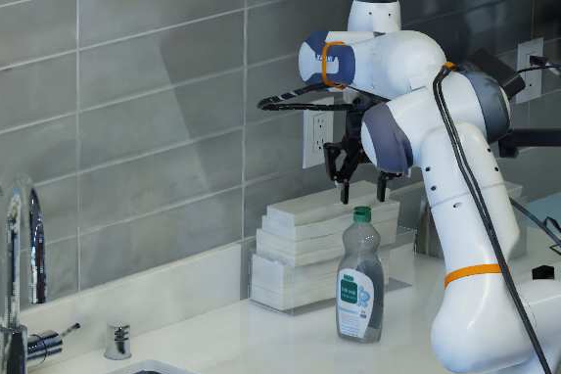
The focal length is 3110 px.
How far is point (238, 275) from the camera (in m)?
5.35
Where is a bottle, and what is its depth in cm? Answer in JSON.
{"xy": [360, 277], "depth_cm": 511.4}
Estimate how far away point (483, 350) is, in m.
4.34
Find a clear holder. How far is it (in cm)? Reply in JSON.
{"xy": [311, 284], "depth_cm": 528.5}
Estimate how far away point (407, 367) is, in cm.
503.9
